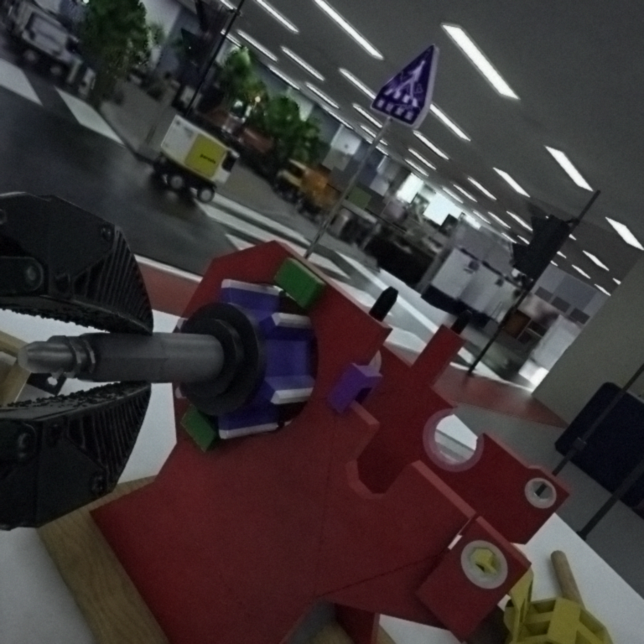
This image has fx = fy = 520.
* **farther of point [7, 292] and the roller located at [248, 344]:** The roller located at [248, 344].
* **further back: point [301, 359] or point [21, 302]:** Point [301, 359].
* **point [452, 340] camera depth:** 12.3 inches.
* **lens-to-point [101, 594] distance:** 10.5 inches.
* **point [49, 426] z distance from camera:** 4.8 inches.
* **camera-to-point [279, 477] distance:** 9.3 inches.
* **true distance point [452, 340] to the roller located at [248, 344]:** 5.7 inches.
* **point [279, 477] / point [21, 302] distance:** 5.6 inches.
